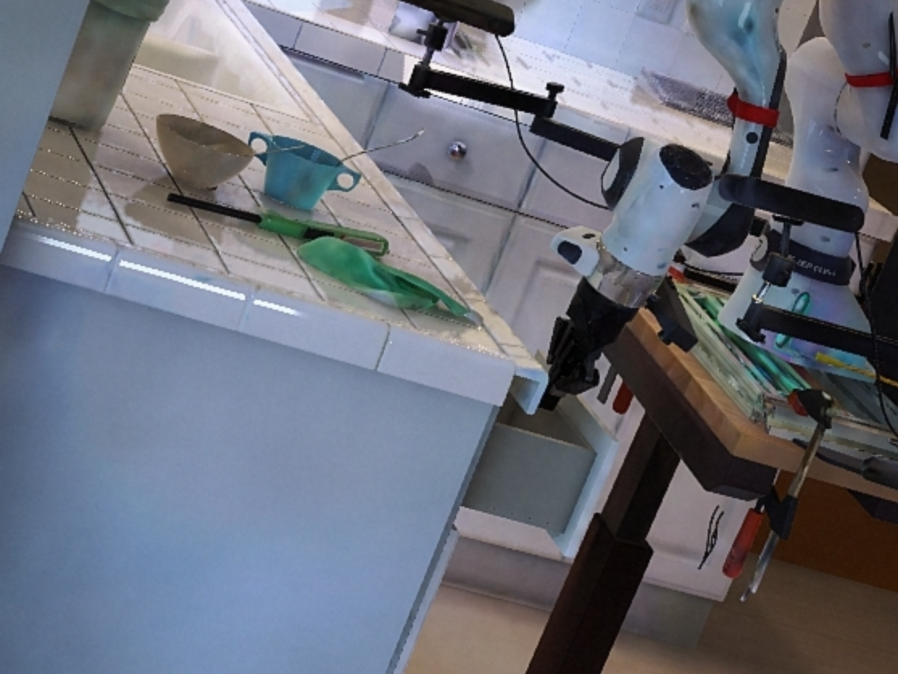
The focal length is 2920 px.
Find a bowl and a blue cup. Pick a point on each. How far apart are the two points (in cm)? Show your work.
Bowl: at (216, 163), depth ≈ 341.7 cm
Blue cup: at (291, 173), depth ≈ 353.2 cm
Difference across the image ≈ 7.8 cm
Depth difference = 353.2 - 341.7 = 11.5 cm
Straight-line distance = sqrt(difference across the image^2 + depth difference^2) = sqrt(7.8^2 + 11.5^2) = 13.9 cm
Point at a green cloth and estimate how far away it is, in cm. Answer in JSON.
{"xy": [363, 271], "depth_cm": 330.3}
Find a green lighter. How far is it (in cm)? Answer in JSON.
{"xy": [265, 221], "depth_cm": 338.3}
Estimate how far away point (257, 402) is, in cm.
319.1
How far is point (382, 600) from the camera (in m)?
3.32
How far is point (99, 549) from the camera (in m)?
3.20
